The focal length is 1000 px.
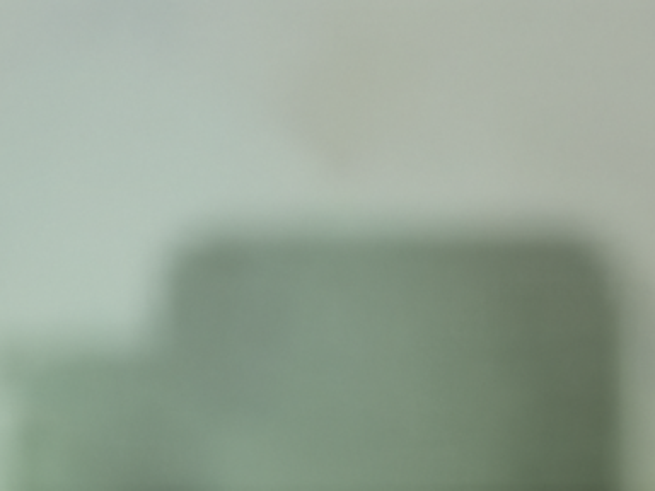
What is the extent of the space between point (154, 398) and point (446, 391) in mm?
28

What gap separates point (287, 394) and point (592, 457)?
0.091 feet

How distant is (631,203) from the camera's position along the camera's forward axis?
9.1cm

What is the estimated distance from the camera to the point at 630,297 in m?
0.090

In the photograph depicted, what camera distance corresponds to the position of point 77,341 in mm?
99

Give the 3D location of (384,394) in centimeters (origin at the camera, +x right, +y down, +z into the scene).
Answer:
(0.5, 1.4, 9.2)

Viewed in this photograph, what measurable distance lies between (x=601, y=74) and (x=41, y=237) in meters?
0.057

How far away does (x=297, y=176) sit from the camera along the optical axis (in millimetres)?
97

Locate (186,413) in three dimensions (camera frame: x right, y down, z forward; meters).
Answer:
(-0.013, 0.016, 0.095)

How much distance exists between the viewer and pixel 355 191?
0.315 feet

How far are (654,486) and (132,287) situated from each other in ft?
0.169

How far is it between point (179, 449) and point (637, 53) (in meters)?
0.056

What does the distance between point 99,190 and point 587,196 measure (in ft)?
0.157

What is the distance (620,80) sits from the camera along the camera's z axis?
0.093 meters

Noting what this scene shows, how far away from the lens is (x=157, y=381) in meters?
0.097

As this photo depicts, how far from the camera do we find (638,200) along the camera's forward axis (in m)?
0.091

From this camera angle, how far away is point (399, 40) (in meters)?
0.098

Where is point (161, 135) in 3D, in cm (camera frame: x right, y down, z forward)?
(-1.7, -1.1, 10.1)
